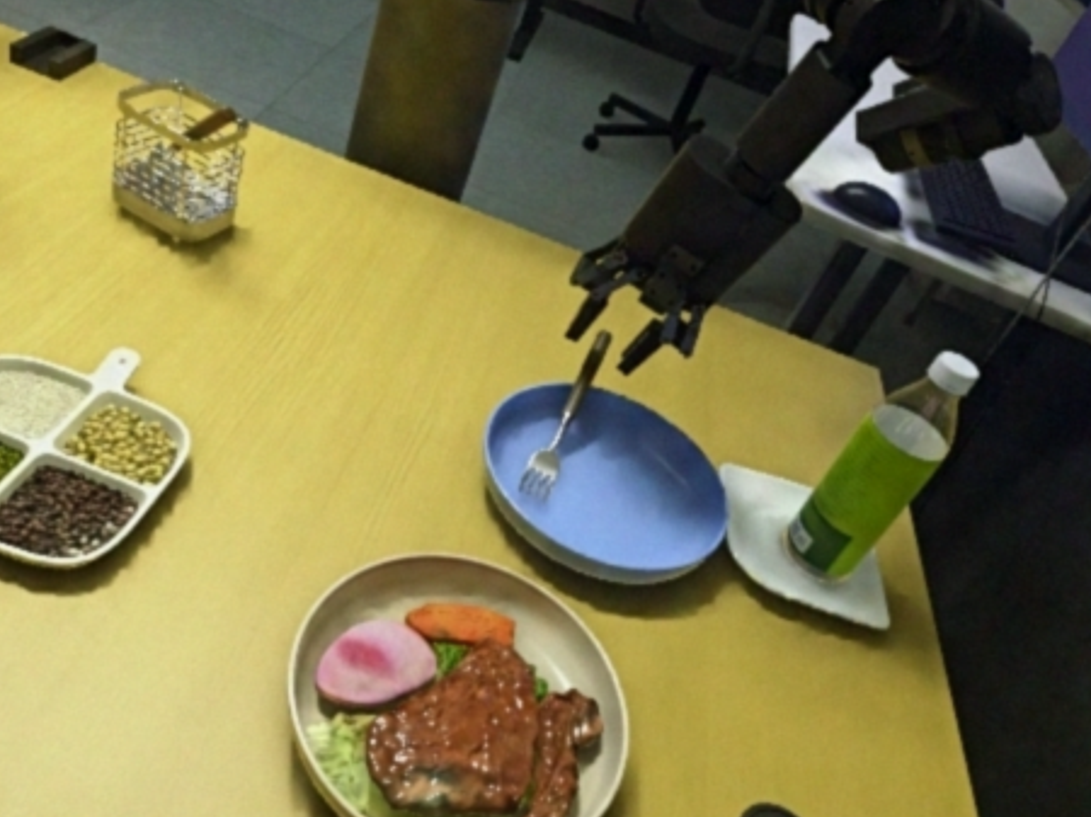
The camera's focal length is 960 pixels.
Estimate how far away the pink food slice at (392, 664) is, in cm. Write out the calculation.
Physical span ≈ 7.2 cm
Opposite edges: (320, 664), (436, 664)
Apparent span = 436 - 320 = 116 px
Depth = focal length * physical span / apparent span = 960 * 7.2 / 116 = 59.6 cm
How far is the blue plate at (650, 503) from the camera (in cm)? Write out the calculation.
Physical span ≈ 20.6 cm
Opposite edges: (487, 426), (720, 543)
Apparent span = sqrt((720 - 487)^2 + (543 - 426)^2) = 261 px
Depth = focal length * physical span / apparent span = 960 * 20.6 / 261 = 75.8 cm
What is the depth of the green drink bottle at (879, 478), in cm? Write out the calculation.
Physical span ≈ 6.2 cm
Opposite edges: (841, 450), (909, 501)
Apparent span = sqrt((909 - 841)^2 + (501 - 450)^2) = 85 px
Depth = focal length * physical span / apparent span = 960 * 6.2 / 85 = 70.0 cm
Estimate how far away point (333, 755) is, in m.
0.532
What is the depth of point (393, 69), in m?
1.080
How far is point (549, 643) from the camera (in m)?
0.644
